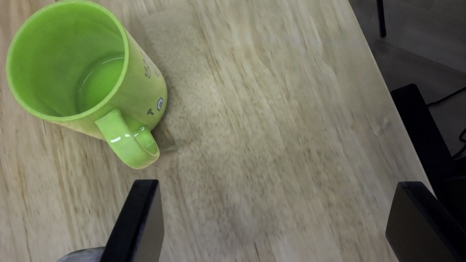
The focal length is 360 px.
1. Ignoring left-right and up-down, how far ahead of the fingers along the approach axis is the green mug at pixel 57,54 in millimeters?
186 mm.
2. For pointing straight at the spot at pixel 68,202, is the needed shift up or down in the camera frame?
Down.
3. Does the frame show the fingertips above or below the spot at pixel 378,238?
Above.
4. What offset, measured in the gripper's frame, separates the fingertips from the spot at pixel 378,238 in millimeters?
Right: 102 mm, down: 135 mm, forward: 125 mm.
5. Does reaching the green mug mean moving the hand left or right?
Left.
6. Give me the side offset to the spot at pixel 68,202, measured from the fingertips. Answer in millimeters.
Left: 158 mm.
